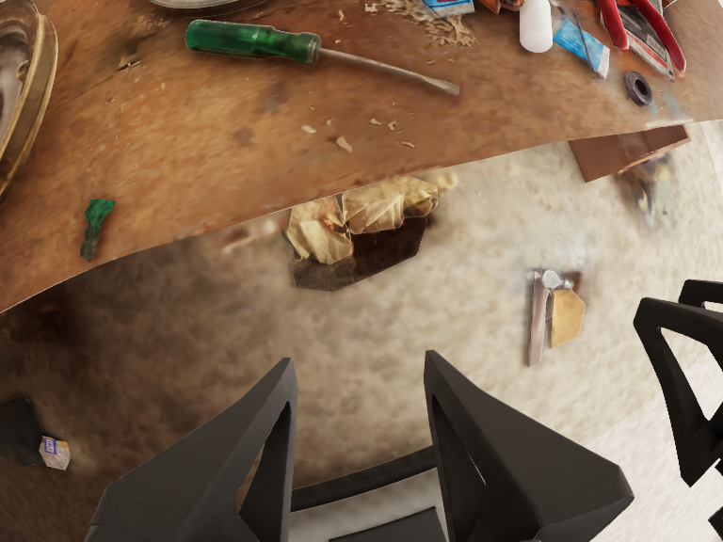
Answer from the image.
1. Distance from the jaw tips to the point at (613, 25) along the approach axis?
21.1 cm.
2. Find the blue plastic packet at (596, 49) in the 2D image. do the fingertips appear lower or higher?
Lower.
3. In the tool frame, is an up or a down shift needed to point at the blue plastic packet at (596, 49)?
Up.
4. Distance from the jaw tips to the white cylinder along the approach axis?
18.7 cm.
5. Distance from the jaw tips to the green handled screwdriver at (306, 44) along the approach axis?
15.6 cm.
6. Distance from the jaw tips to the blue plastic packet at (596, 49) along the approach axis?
20.9 cm.
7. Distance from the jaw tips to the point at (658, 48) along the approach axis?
23.1 cm.
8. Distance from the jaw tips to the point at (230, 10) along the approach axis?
19.0 cm.
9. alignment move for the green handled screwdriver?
Left 3.1 cm, up 12.0 cm.
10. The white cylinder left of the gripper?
No.
